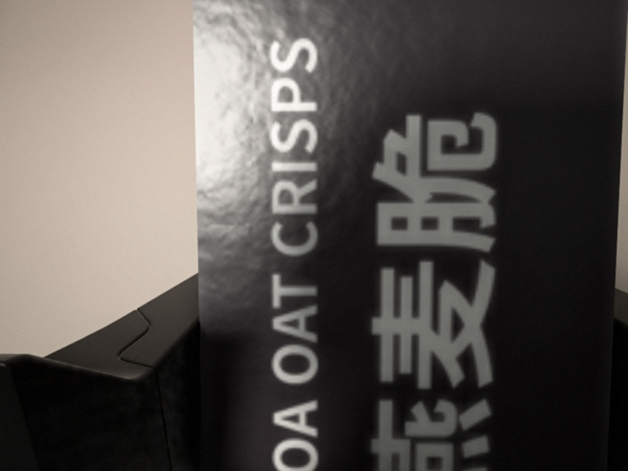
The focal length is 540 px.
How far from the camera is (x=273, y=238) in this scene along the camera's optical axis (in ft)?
0.238

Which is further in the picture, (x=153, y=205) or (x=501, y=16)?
(x=153, y=205)

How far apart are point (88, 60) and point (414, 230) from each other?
21.9 cm

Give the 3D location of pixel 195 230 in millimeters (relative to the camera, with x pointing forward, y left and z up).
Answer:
(246, 54, 2)

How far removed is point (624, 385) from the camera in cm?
7.2

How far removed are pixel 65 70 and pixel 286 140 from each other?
0.211 meters

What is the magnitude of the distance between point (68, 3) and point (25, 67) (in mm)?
34

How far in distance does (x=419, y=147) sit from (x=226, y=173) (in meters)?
0.026

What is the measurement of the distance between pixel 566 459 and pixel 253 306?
4.8 cm

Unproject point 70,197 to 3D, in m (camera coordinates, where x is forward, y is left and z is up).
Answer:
(0.246, 0.112, 0.018)

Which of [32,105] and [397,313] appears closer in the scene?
[397,313]

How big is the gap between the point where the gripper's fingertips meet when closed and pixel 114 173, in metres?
0.172

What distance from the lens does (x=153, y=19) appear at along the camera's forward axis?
23.9 centimetres

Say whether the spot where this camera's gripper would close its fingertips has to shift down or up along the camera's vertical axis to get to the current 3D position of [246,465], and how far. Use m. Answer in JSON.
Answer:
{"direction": "down", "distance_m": 0.024}

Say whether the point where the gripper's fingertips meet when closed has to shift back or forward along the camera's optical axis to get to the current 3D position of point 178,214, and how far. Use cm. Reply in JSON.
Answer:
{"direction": "forward", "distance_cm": 13.4}

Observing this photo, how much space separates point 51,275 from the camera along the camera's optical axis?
0.817 feet

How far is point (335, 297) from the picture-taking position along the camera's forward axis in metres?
0.073

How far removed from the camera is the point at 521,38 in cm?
7.0

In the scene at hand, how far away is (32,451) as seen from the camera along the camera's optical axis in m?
0.040

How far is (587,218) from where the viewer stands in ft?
0.234

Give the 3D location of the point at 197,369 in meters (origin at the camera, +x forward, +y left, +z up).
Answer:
(0.074, 0.016, -0.018)

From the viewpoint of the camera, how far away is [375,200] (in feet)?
0.236

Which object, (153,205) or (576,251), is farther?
(153,205)

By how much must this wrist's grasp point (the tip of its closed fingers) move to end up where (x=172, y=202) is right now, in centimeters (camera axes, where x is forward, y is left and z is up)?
(13.3, 7.6, 2.3)
